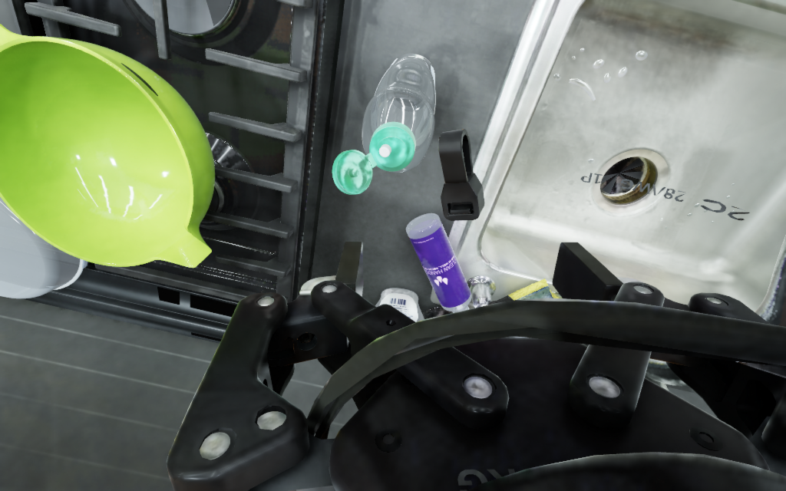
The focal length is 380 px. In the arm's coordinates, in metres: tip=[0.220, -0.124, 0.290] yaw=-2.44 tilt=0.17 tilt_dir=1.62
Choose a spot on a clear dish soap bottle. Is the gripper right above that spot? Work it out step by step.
Clear dish soap bottle: at (400, 133)
Going straight down, the gripper lands at: (443, 100)
Offset right in the picture ≈ -0.033 m
Offset up in the picture ≈ 0.026 m, ignoring height (the point only appears below the landing spot because of the viewpoint)
Picture right, in the arm's axes = (cos(yaw), sin(yaw)) = (cos(-2.44), sin(-2.44)) = (-0.764, -0.645)
Picture up, in the arm's axes = (-sin(yaw), cos(yaw)) = (0.645, -0.764)
Move = offset right × picture right + offset up × picture up = -0.033 × (-0.764, -0.645) + 0.026 × (0.645, -0.764) = (0.042, 0.001) m
New position = tip + move = (0.220, -0.124) + (0.042, 0.001) = (0.262, -0.123) m
Distance to move = √(0.042² + 0.001²) = 0.042 m
Lined up (within 0.02 m)? 0.042 ≥ 0.02, so no
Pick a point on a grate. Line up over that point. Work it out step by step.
Grate: at (303, 58)
Going straight down, the gripper lands at: (443, 100)
Offset right in the picture ≈ -0.133 m
Offset up in the picture ≈ 0.051 m
Picture right, in the arm's axes = (cos(yaw), sin(yaw)) = (cos(-2.44), sin(-2.44)) = (-0.764, -0.645)
Picture up, in the arm's axes = (-sin(yaw), cos(yaw)) = (0.645, -0.764)
Move = offset right × picture right + offset up × picture up = -0.133 × (-0.764, -0.645) + 0.051 × (0.645, -0.764) = (0.135, 0.047) m
New position = tip + move = (0.220, -0.124) + (0.135, 0.047) = (0.355, -0.077) m
Distance to move = √(0.135² + 0.047²) = 0.143 m
Lined up before the move (within 0.02 m)? 0.143 ≥ 0.02, so no
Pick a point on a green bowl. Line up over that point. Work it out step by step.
Green bowl: at (75, 149)
Going straight down, the gripper lands at: (443, 100)
Offset right in the picture ≈ -0.361 m
Offset up in the picture ≈ -0.031 m
Picture right, in the arm's axes = (cos(yaw), sin(yaw)) = (cos(-2.44), sin(-2.44)) = (-0.764, -0.645)
Picture up, in the arm's axes = (-sin(yaw), cos(yaw)) = (0.645, -0.764)
Move = offset right × picture right + offset up × picture up = -0.361 × (-0.764, -0.645) + (-0.031) × (0.645, -0.764) = (0.256, 0.257) m
New position = tip + move = (0.220, -0.124) + (0.256, 0.257) = (0.476, 0.133) m
Distance to move = √(0.256² + 0.257²) = 0.363 m
Lined up before the move (within 0.02 m)? 0.363 ≥ 0.02, so no
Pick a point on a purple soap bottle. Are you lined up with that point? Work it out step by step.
Purple soap bottle: at (433, 243)
Going straight down, the gripper lands at: (443, 100)
Offset right in the picture ≈ 0.000 m
Offset up in the picture ≈ -0.165 m
Picture right, in the arm's axes = (cos(yaw), sin(yaw)) = (cos(-2.44), sin(-2.44)) = (-0.764, -0.645)
Picture up, in the arm's axes = (-sin(yaw), cos(yaw)) = (0.645, -0.764)
Move = offset right × picture right + offset up × picture up = 0.000 × (-0.764, -0.645) + (-0.165) × (0.645, -0.764) = (-0.106, 0.126) m
New position = tip + move = (0.220, -0.124) + (-0.106, 0.126) = (0.114, 0.002) m
Distance to move = √((-0.106)² + 0.126²) = 0.165 m
Lined up (within 0.02 m)? 0.165 ≥ 0.02, so no
